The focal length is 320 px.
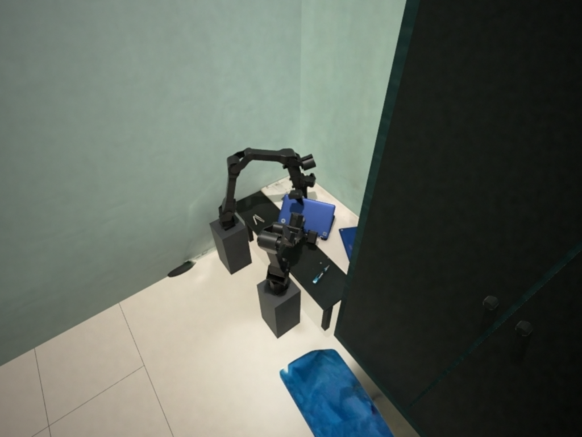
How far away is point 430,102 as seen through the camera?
59.2 centimetres

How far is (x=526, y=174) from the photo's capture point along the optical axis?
51.3 centimetres

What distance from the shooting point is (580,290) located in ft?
1.723

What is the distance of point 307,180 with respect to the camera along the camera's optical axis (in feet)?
4.815

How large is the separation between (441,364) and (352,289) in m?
0.367

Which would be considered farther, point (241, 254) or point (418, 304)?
point (241, 254)

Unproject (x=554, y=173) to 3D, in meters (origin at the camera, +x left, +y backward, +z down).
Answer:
(-0.400, -0.480, -0.069)

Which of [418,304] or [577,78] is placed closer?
[577,78]

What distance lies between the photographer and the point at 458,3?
48.2cm

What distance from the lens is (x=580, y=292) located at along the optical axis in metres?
0.526

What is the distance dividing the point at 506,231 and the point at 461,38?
34.5cm

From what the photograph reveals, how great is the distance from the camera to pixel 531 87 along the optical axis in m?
0.455

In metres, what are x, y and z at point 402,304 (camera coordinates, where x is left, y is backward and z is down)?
(-0.339, -0.959, 0.261)

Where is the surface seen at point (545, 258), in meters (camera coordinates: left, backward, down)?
(-0.442, -0.547, 0.069)

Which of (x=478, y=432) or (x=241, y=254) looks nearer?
(x=478, y=432)

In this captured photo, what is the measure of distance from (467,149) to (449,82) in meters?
0.122

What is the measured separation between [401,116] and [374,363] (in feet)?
3.454

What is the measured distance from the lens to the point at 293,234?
128.8 cm

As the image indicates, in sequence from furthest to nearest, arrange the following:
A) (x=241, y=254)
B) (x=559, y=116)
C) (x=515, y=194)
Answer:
(x=241, y=254)
(x=515, y=194)
(x=559, y=116)

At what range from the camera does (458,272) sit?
2.365 ft

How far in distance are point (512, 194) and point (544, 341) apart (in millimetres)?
316

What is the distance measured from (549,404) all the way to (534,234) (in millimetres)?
418

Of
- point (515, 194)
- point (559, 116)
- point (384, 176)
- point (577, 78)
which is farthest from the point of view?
point (384, 176)
